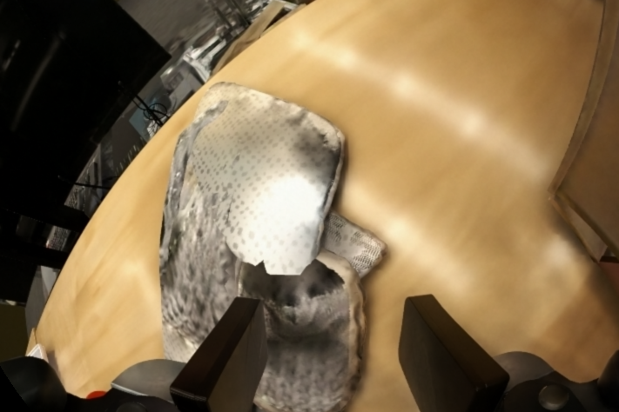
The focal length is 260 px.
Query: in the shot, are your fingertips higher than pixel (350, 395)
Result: Yes.
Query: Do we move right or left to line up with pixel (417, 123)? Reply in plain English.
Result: Right, as far as I can tell.
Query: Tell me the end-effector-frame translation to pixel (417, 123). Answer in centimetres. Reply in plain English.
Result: Using the gripper's own axes, the move from the fingertips to pixel (417, 123) is 3.8 centimetres to the right, 6.4 centimetres up and 4.8 centimetres forward.
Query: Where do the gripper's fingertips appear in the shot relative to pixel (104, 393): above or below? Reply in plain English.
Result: The gripper's fingertips appear above pixel (104, 393) in the shot.
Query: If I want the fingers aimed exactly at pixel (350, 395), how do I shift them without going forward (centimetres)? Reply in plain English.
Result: Move 0.7 centimetres to the right and 4.4 centimetres down.
